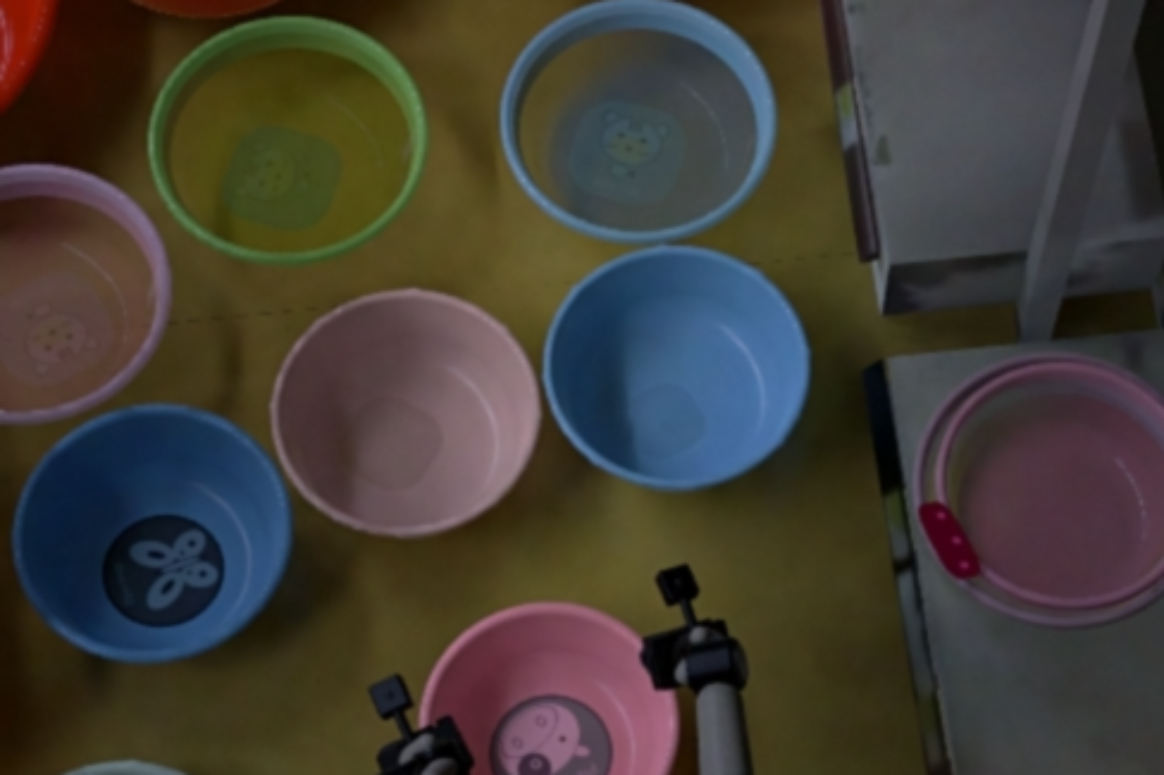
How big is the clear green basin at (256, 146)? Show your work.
True span: about 37.3 cm
Edges: (147, 141), (428, 141)
Span in the image = 428 - 147 = 281 px
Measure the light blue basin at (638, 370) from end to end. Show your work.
True span: about 34.7 cm
Edges: (543, 368), (810, 368)
Span in the image = 810 - 543 = 267 px
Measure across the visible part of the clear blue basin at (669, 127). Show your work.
True span: about 37.1 cm
Edges: (500, 121), (776, 121)
Span in the image = 776 - 500 = 276 px
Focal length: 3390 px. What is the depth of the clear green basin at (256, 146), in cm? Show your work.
Depth = focal length * true span / span in the image = 3390 * 37.3 / 281 = 450.0 cm
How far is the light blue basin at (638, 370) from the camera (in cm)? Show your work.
Depth = focal length * true span / span in the image = 3390 * 34.7 / 267 = 440.6 cm
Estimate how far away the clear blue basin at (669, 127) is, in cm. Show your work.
Depth = focal length * true span / span in the image = 3390 * 37.1 / 276 = 455.7 cm
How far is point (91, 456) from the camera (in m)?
4.38
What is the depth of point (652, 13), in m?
4.64
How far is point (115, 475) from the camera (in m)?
4.43
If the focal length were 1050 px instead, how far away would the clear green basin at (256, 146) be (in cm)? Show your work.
Depth = focal length * true span / span in the image = 1050 * 37.3 / 281 = 139.4 cm
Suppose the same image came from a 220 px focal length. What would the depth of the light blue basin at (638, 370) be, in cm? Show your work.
Depth = focal length * true span / span in the image = 220 * 34.7 / 267 = 28.6 cm
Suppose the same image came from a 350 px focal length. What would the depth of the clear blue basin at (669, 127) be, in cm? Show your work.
Depth = focal length * true span / span in the image = 350 * 37.1 / 276 = 47.0 cm
